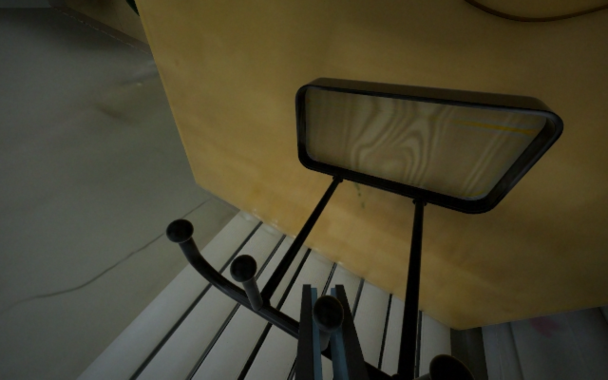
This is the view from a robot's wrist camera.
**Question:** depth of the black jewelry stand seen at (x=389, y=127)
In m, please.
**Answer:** Maybe 0.188 m.

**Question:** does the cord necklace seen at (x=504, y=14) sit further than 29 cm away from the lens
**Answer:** No.

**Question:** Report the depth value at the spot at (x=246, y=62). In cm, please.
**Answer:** About 28.0 cm from the camera.

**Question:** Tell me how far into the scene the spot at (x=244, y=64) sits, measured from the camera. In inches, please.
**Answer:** The depth is 11.1 in.

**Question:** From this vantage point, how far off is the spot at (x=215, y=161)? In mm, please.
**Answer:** The spot at (x=215, y=161) sits about 480 mm away.

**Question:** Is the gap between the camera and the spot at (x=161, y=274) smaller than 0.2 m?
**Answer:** No.

